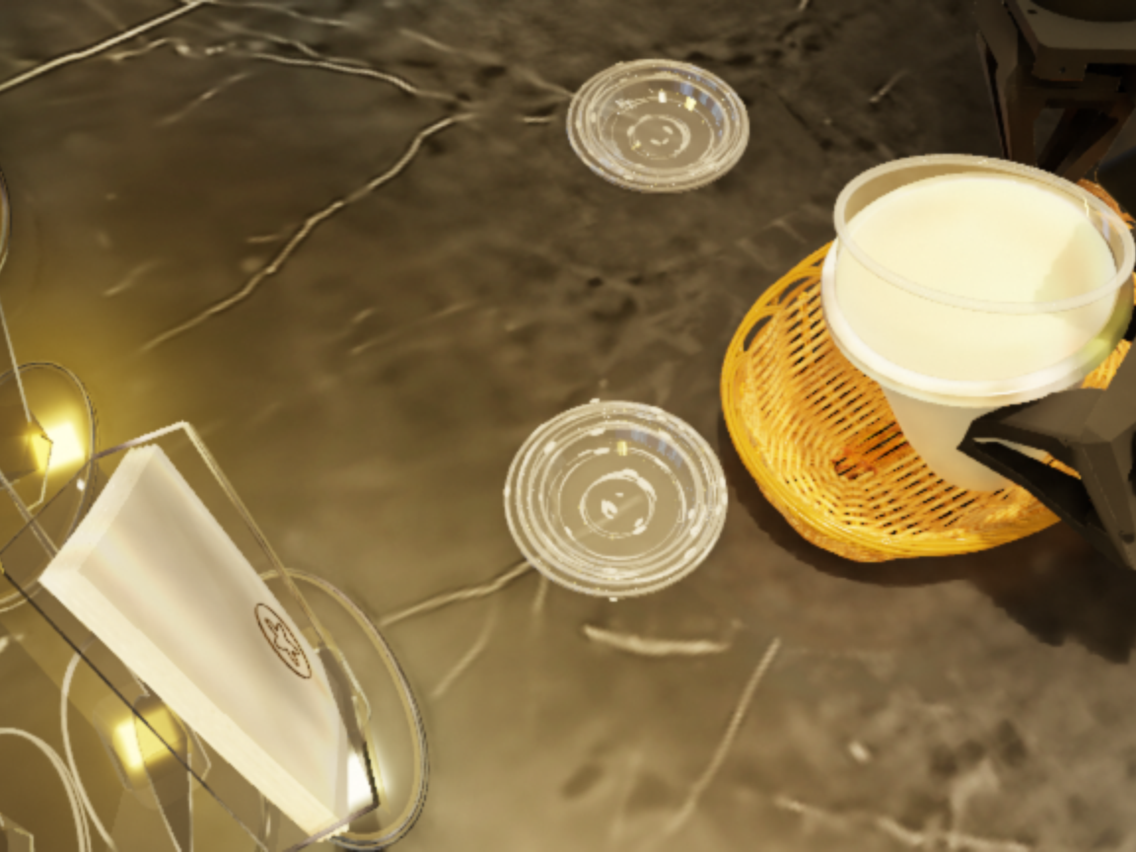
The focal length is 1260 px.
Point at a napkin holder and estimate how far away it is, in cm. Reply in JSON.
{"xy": [328, 624], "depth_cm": 49.1}
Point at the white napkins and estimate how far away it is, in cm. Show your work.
Pixel: (131, 561)
Opposite edges: (90, 509), (336, 756)
Apparent size = √((336 - 90)² + (756 - 509)²) = 349 px
Physical size ≈ 11.0 cm
Depth = focal length × physical size / apparent size = 1260 × 11.0 / 349 = 39.7 cm
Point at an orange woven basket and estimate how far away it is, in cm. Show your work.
Pixel: (752, 440)
Opposite edges: (751, 309), (950, 554)
Apparent size = √((950 - 751)² + (554 - 309)²) = 316 px
Physical size ≈ 13.2 cm
Depth = focal length × physical size / apparent size = 1260 × 13.2 / 316 = 52.6 cm
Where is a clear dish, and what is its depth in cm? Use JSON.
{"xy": [643, 525], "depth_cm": 52.3}
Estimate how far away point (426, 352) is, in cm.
56.9
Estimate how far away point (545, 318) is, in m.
0.583
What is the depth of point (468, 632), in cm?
49.9
